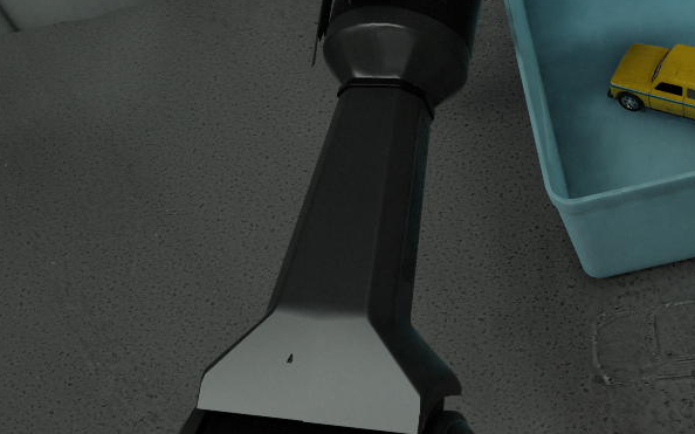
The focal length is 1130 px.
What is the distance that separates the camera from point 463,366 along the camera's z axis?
0.698 m

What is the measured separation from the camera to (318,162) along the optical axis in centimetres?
41.3

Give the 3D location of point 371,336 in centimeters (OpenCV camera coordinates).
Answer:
(0.8, 3.9, 37.0)

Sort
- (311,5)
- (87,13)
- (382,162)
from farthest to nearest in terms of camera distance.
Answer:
(87,13) → (311,5) → (382,162)

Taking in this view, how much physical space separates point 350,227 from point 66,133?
58.8 cm

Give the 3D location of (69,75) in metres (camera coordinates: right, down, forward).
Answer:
(-0.232, -0.119, 0.969)

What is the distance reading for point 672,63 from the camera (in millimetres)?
729

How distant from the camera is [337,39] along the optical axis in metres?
0.420

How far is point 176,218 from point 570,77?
304mm

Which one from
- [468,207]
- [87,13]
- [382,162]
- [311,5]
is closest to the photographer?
[382,162]

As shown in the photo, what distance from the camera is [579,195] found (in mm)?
739

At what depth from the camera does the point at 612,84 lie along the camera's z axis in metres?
0.755

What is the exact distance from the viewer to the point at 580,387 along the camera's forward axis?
666 mm

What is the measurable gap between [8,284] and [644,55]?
48.5cm

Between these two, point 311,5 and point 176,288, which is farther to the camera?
point 311,5

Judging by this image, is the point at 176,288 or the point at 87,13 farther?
the point at 87,13

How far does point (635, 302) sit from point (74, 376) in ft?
1.242

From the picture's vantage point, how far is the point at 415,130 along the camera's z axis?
408 millimetres

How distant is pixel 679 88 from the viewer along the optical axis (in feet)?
2.432

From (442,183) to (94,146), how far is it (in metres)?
0.295

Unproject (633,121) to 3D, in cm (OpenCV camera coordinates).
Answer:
(19.5, -6.6, 76.1)

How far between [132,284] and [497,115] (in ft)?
0.939
